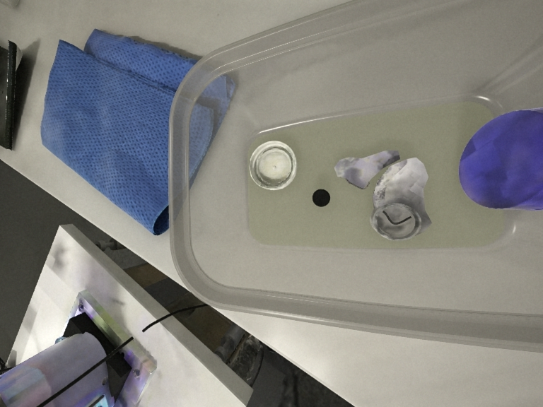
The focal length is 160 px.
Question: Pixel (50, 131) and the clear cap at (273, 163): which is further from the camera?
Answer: pixel (50, 131)

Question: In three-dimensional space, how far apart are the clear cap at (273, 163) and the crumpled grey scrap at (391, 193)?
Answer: 7.1 centimeters

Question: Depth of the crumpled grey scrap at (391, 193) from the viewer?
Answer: 8.8 centimeters

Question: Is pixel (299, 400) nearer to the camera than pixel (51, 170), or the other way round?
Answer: pixel (51, 170)

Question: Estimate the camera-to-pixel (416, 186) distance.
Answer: 8.5 centimeters

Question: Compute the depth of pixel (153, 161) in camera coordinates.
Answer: 13.9 centimeters

